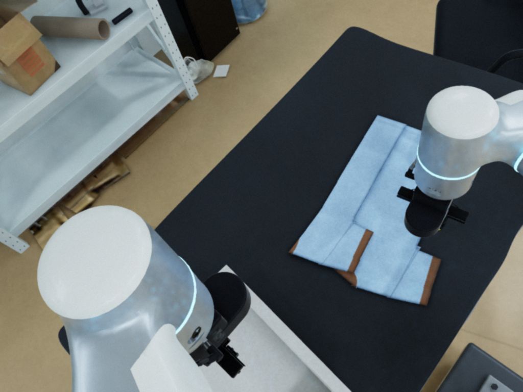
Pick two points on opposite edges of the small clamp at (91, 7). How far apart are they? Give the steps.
Physical span ≈ 12.0 cm
Endpoints: (79, 7), (107, 7)
Span in the image = 107 - 79 = 28 px
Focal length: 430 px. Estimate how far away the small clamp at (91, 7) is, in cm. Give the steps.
Depth = focal length × physical span / span in the image = 430 × 12.0 / 28 = 184.3 cm
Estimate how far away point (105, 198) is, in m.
2.139
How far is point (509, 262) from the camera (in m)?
1.629
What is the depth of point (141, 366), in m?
0.329
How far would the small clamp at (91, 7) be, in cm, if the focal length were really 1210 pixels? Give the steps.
Depth = focal length × physical span / span in the image = 1210 × 12.0 / 28 = 518.6 cm
